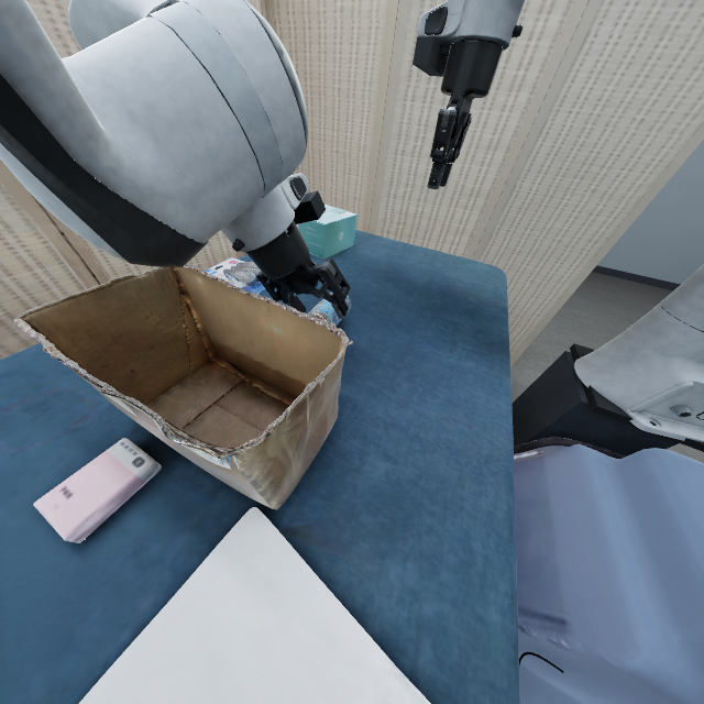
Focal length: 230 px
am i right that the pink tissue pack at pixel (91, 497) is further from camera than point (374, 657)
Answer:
Yep
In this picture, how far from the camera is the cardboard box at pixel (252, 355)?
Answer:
The cardboard box at pixel (252, 355) sits 318 millimetres from the camera.
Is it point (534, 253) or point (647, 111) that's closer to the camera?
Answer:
Measured from the camera, the closer of point (534, 253) and point (647, 111) is point (647, 111).
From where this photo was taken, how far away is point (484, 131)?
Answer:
Along the camera's viewing axis, point (484, 131) is 874 millimetres out.
